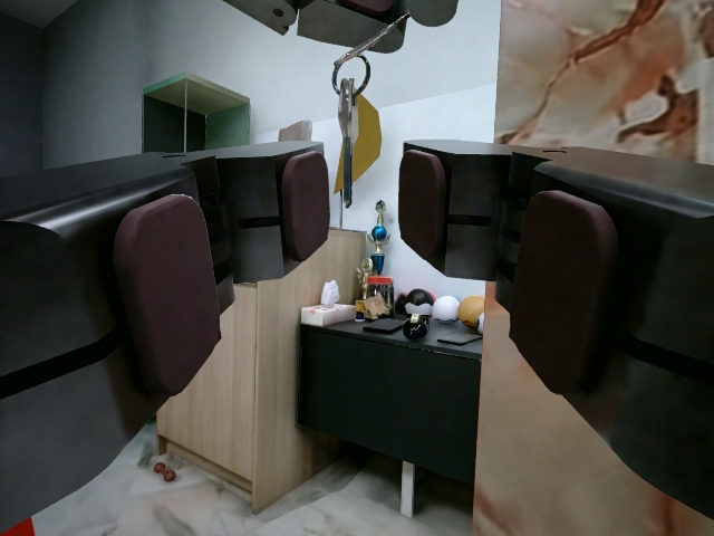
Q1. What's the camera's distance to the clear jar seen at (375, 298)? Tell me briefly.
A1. I'd say 144.5 centimetres.

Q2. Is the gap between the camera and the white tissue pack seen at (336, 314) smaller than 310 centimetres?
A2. yes

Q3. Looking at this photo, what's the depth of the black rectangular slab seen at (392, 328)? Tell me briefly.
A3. It's about 125.3 centimetres away.

